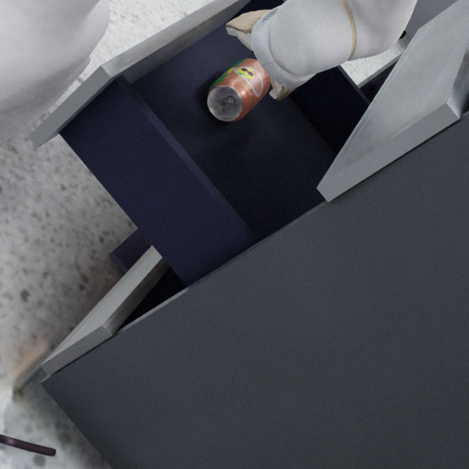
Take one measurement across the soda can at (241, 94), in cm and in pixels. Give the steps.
Actual span ≈ 6.5 cm
Opposite edges: (222, 74), (253, 106)
Span in pixels = sqrt((253 - 222)^2 + (106 - 74)^2) = 45 px
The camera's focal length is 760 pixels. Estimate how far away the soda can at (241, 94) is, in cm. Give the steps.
Depth = focal length * actual span / span in pixels = 760 * 6.5 / 45 = 109.8 cm
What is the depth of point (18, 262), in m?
1.199
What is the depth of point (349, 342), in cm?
78.3
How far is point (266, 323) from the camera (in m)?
0.820
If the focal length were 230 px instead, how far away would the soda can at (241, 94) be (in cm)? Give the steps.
Depth = focal length * actual span / span in pixels = 230 * 6.5 / 45 = 33.2 cm
